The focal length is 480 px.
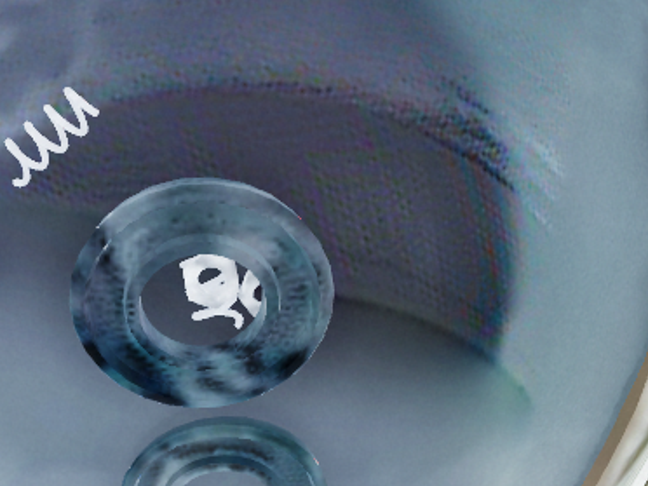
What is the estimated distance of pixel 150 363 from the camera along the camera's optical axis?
0.283 ft

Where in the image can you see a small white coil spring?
(13, 148)

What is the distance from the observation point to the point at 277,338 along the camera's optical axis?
0.09 metres

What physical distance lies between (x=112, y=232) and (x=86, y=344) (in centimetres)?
2.4

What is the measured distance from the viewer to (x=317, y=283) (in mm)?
85

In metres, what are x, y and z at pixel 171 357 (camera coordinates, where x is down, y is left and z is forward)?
(0.022, 0.028, 0.085)

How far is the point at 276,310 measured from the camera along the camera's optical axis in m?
0.09

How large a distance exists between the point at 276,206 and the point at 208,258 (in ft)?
0.05

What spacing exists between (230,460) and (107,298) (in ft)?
0.15

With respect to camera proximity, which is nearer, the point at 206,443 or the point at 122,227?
the point at 122,227

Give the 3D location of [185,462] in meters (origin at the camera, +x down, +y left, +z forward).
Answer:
(0.049, 0.028, 0.095)

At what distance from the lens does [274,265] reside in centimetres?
8.4

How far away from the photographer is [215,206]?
76mm

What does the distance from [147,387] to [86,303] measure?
0.02 metres

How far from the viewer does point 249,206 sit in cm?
7.5

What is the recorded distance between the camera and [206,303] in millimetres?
79
